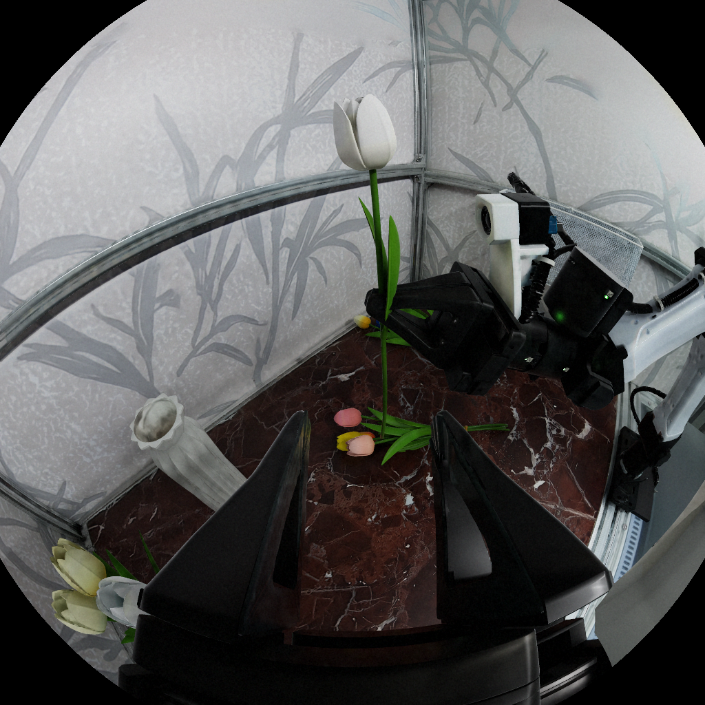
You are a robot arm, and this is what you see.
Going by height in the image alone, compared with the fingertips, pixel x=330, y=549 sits lower.
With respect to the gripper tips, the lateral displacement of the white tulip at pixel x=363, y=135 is 0.1 cm to the left.
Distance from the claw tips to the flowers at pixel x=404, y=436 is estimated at 35.6 cm.
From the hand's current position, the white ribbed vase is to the left.
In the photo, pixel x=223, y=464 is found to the left of the gripper.
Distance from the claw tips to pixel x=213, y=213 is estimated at 40.2 cm.
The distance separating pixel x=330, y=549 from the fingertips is 36.4 cm.
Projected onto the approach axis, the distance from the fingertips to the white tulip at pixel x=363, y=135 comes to 9.5 cm.
